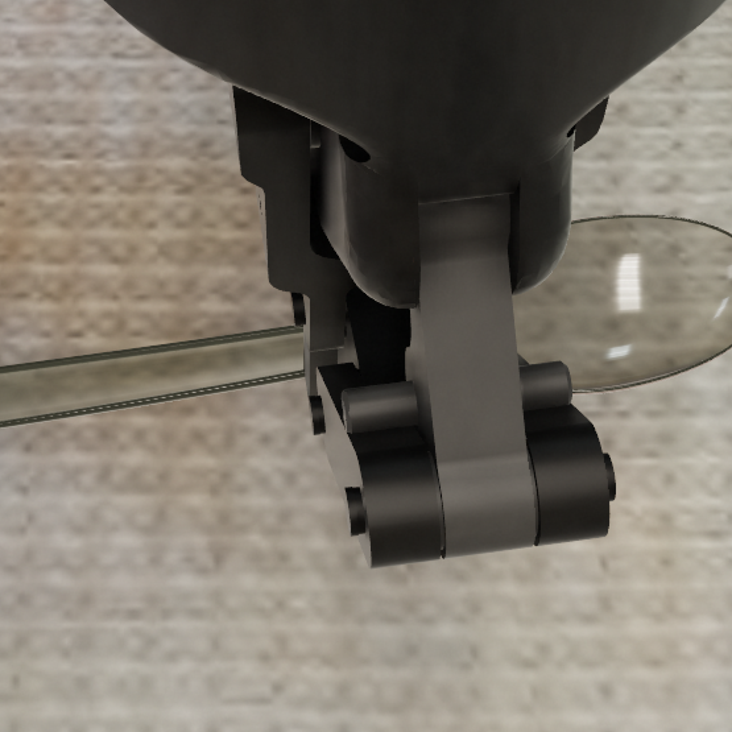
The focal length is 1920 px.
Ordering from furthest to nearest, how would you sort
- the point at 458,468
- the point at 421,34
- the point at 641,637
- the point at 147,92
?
the point at 147,92 → the point at 641,637 → the point at 458,468 → the point at 421,34

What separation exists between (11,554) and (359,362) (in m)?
0.128

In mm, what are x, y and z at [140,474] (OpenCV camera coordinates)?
(-41, 20, 349)

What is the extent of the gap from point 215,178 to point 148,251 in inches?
0.79

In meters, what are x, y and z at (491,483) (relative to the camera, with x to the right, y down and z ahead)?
(0.012, 0.012, 0.188)

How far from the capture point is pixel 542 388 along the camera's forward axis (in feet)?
0.658

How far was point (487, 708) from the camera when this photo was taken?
1.084ft

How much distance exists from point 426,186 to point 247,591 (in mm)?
177

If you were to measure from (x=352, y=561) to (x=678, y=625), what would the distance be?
0.191ft

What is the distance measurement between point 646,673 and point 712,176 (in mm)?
99

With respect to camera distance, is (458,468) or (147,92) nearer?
(458,468)

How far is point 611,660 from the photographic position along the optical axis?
1.093 feet

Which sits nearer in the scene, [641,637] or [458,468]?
[458,468]

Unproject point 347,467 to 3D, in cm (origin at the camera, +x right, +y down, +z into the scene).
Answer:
(-0.2, 1.1, 20.7)

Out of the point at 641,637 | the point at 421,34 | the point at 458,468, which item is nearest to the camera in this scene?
the point at 421,34

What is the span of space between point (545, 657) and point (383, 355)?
4.45 inches

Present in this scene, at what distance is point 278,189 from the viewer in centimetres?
20.8

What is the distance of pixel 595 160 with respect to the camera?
373mm

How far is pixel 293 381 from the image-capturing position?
0.356m

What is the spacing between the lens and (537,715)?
1.082 ft

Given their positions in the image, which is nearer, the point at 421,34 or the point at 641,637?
the point at 421,34

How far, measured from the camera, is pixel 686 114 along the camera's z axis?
1.234 feet

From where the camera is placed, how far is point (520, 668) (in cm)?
33.3
